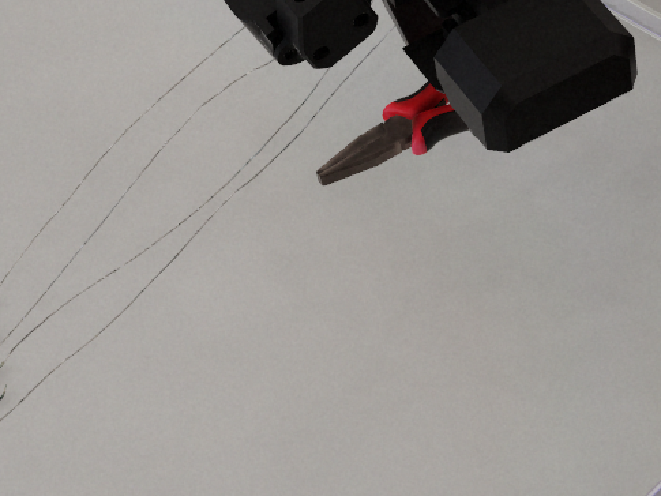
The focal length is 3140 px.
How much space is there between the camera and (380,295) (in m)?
1.225

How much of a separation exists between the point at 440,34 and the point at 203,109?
0.188 meters

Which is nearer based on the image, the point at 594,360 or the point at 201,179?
the point at 594,360

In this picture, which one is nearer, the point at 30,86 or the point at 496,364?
the point at 496,364

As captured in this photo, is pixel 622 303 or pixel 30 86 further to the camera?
pixel 30 86

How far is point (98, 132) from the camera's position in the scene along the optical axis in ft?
4.251

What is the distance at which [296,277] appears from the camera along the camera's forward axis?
1235mm

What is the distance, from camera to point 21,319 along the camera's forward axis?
1236 mm

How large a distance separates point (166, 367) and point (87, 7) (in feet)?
0.661

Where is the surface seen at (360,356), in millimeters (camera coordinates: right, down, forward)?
(12, 42, 1207)

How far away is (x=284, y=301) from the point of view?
122.8 cm

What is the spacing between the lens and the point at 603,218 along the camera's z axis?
1237 millimetres

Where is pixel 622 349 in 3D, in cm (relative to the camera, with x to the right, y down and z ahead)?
(11.1, 3.9, 119.5)

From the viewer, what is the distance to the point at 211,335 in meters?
1.221

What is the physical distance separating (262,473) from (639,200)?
19.1 centimetres

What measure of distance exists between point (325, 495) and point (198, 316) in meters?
0.102

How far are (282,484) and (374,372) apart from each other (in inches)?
2.38

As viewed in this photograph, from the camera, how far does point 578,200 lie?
1.245 m

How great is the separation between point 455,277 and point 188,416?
11.9cm

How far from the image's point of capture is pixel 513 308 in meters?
1.213

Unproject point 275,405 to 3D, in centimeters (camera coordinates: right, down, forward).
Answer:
(-2.1, 6.0, 119.6)
